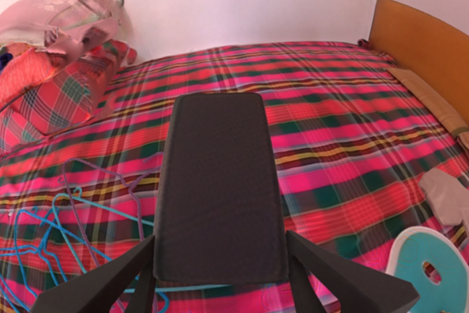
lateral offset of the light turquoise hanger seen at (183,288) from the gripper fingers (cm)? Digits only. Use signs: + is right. -5.0
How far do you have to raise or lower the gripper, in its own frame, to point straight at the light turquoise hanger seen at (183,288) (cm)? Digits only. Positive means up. -14.9
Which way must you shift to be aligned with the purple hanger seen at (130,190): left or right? left
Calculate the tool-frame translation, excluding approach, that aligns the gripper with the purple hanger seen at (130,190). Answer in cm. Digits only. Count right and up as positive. (-16.1, -8.3)
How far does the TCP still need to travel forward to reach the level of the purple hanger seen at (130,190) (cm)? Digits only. 21.5
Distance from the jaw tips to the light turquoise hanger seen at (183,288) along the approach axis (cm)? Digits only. 6.8
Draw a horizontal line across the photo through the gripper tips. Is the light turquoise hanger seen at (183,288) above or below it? below
